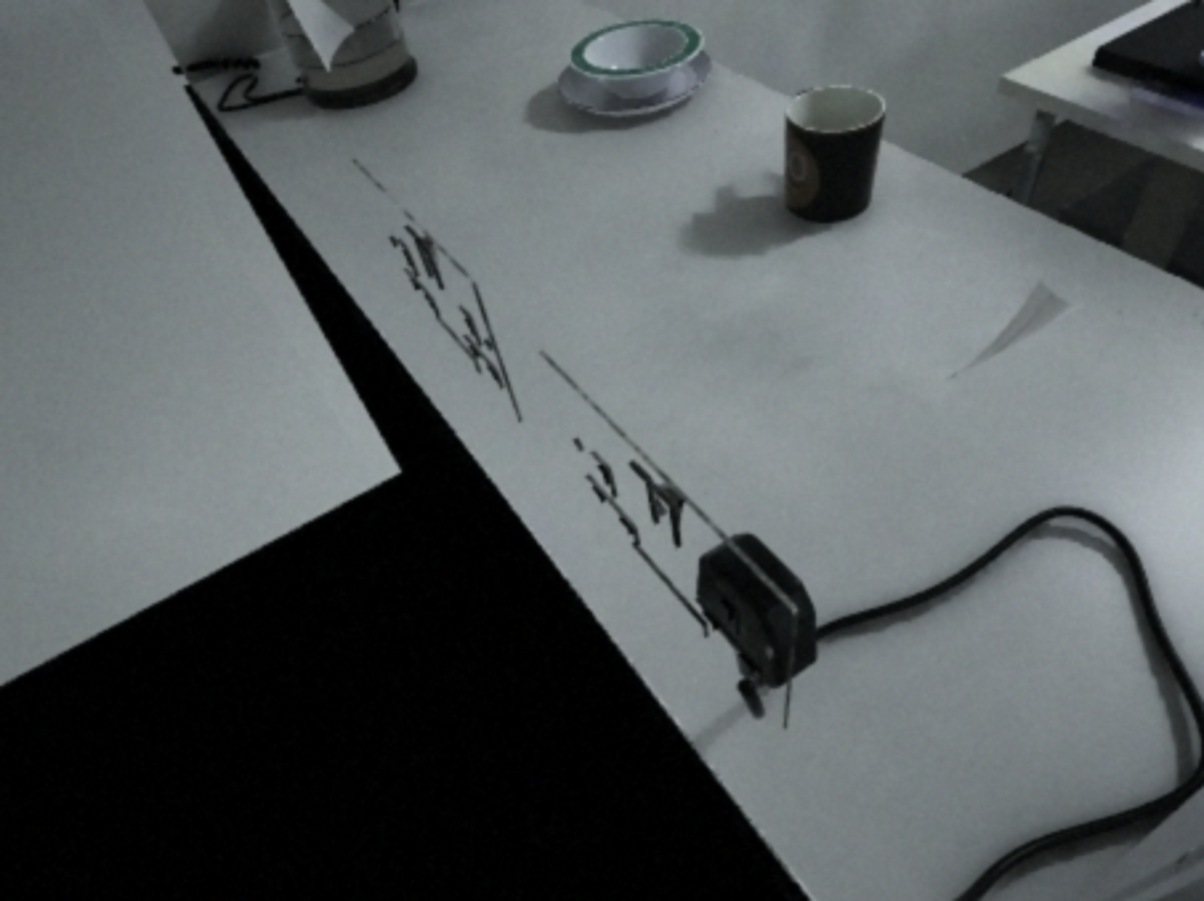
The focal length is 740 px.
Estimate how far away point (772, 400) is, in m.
0.60
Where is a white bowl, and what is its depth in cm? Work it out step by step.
Position in the image: (647, 62)
Edges: (568, 58), (690, 58)
Size in the image = 690 − 568 = 122 px
Physical size ≈ 15.3 cm
Depth = focal length × physical size ÷ size in the image = 740 × 15.3 ÷ 122 = 92.8 cm
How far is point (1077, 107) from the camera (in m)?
1.10
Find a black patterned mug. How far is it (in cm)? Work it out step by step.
Position in the image: (817, 179)
Edges: (834, 85), (834, 222)
Size in the image = 222 − 85 = 137 px
Physical size ≈ 12.8 cm
Depth = focal length × physical size ÷ size in the image = 740 × 12.8 ÷ 137 = 69.1 cm
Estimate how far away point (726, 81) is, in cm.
94.9
